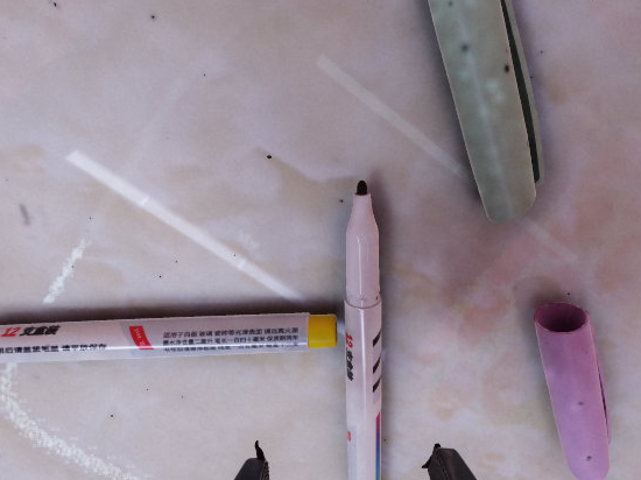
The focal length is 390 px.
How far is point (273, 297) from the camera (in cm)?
11.1
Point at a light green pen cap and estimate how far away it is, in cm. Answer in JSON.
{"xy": [511, 134], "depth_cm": 8.3}
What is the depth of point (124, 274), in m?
0.109
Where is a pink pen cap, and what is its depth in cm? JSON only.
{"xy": [590, 463], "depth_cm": 11.3}
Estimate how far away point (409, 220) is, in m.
0.104
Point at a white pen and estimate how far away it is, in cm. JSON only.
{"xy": [364, 245], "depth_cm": 9.6}
